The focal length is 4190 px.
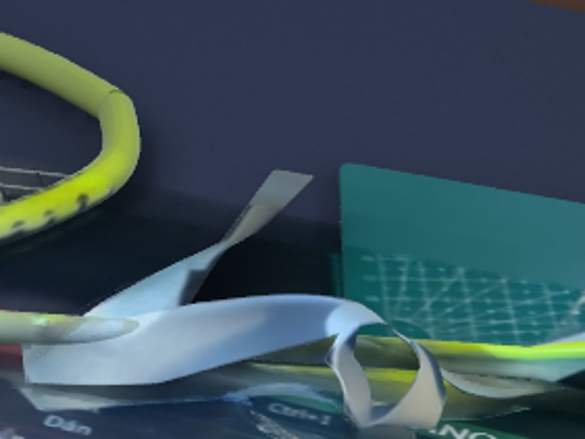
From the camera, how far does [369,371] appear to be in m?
1.11

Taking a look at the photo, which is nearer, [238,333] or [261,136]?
[238,333]

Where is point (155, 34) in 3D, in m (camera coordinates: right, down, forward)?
(-0.042, -0.056, 1.271)

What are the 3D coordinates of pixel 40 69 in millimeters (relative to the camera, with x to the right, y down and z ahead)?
(-74, -44, 1225)

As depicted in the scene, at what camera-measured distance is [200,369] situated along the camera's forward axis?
1.07 meters

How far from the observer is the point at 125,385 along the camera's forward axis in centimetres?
109.3

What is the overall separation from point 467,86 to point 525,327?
0.14m

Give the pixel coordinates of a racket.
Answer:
(69, 80)

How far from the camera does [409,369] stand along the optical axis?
1091 millimetres

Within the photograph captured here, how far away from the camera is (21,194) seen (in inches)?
46.54

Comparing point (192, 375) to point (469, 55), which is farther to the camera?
point (469, 55)

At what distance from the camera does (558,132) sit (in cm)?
123.8

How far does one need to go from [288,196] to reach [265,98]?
9.2 centimetres

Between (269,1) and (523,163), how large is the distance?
118 millimetres

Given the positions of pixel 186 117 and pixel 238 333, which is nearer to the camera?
pixel 238 333

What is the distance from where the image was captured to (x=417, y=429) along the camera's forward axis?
108.9cm

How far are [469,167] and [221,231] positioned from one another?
0.09m

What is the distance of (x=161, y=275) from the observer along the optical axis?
1122 millimetres
